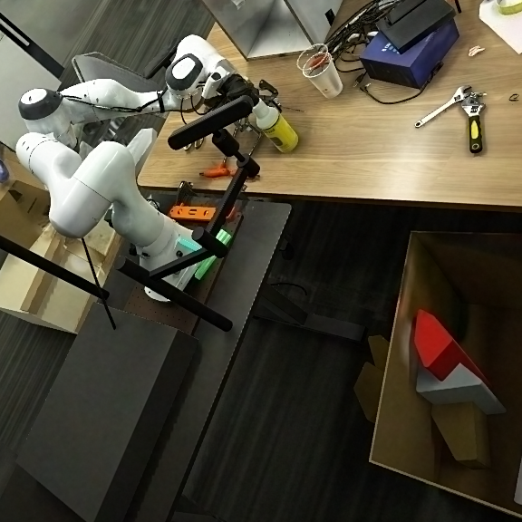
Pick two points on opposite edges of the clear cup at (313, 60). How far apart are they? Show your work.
Real size ≈ 9.9 cm
Opposite edges: (303, 71), (327, 47)
Apparent size = √((327 - 303)² + (71 - 47)²) = 34 px
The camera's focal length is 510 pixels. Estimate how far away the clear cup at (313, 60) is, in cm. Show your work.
Distance = focal length × real size / apparent size = 510 × 9.9 / 34 = 148.5 cm
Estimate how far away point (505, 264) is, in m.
1.372
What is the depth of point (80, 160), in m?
1.289
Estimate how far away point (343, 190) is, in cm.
132.5
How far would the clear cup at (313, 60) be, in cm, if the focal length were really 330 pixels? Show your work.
Distance = focal length × real size / apparent size = 330 × 9.9 / 34 = 96.1 cm
